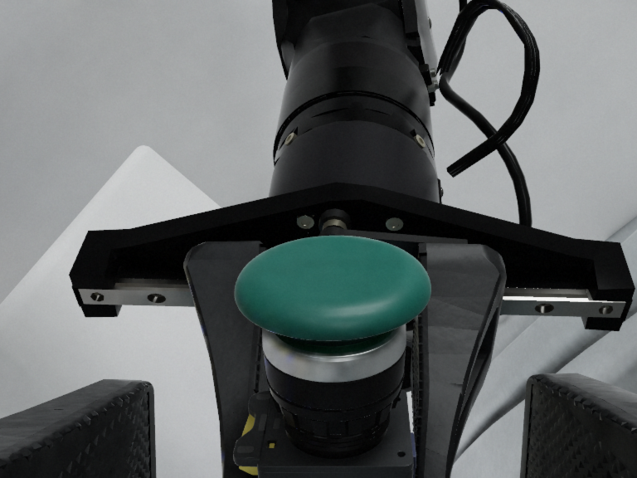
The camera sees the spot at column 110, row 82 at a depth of eighty-one centimetres.
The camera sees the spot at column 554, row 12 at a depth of seventy-four centimetres.
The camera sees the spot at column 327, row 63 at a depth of twenty-six centimetres.
